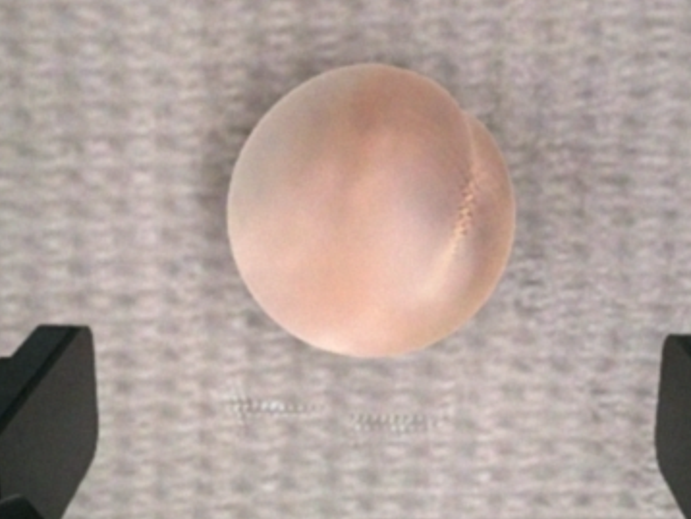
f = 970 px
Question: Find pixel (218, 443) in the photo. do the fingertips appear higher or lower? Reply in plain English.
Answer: In the photo, the fingertips appear higher than pixel (218, 443).

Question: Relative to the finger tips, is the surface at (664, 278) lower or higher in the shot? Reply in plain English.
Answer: In the shot, the surface at (664, 278) appears higher than the finger tips.

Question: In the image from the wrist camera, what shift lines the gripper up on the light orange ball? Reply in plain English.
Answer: 4 millimetres to the left and 20 millimetres up to line up with the light orange ball.

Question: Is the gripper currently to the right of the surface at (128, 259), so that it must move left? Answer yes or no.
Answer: yes

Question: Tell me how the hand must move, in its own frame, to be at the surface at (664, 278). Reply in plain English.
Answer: The TCP reaches the surface at (664, 278) after a tool-frame translation of 74 millimetres to the right, 18 millimetres down and 94 millimetres forward.

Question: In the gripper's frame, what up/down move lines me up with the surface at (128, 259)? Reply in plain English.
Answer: The gripper's vertical error to the surface at (128, 259), expressed in its own frame, is 13 millimetres down.

